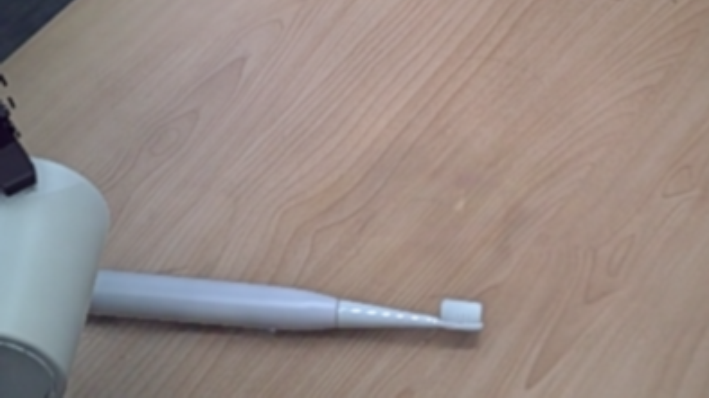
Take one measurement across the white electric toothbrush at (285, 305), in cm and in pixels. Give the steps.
Physical size ≈ 2.2 cm
Endpoints: (284, 329), (287, 288)
Apparent size = sqrt((287 - 284)^2 + (329 - 288)^2) = 41 px
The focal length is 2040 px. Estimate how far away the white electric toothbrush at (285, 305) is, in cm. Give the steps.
Distance from the camera = focal length * physical size / apparent size = 2040 * 2.2 / 41 = 109.5 cm
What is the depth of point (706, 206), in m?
1.206
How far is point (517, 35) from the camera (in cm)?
131.0
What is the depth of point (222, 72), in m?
1.274
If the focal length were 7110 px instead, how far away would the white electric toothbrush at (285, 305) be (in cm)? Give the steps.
Distance from the camera = focal length * physical size / apparent size = 7110 * 2.2 / 41 = 381.5 cm
